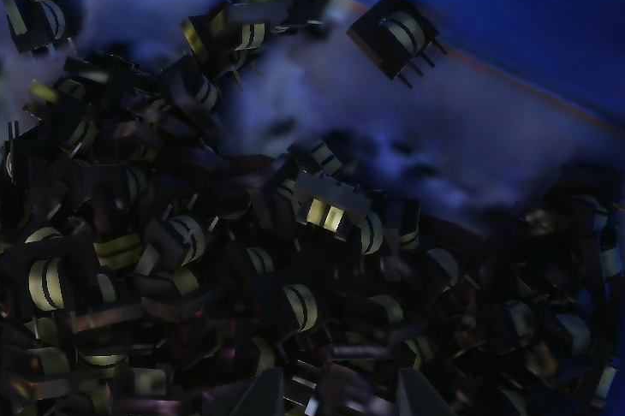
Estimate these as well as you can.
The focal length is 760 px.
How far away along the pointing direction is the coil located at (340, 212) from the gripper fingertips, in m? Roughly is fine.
0.04

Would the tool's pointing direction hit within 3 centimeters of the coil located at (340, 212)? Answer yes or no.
yes

